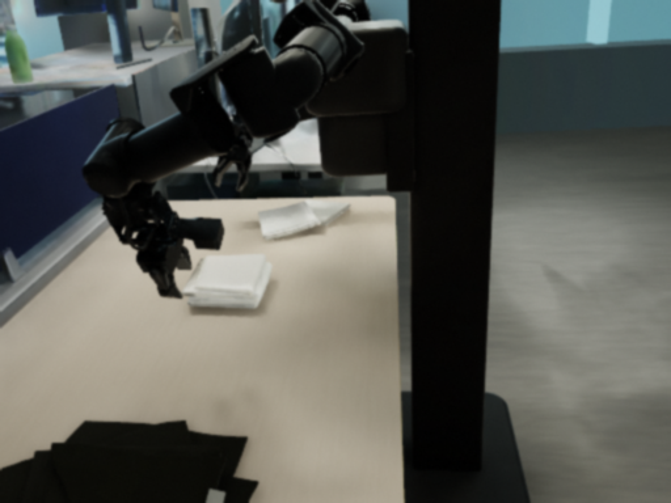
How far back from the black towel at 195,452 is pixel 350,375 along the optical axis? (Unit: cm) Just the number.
24

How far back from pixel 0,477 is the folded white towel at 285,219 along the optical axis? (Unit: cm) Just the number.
93

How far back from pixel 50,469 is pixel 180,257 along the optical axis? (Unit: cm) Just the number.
25

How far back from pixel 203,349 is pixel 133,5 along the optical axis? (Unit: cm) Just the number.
163

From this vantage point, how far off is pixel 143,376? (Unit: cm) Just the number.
125

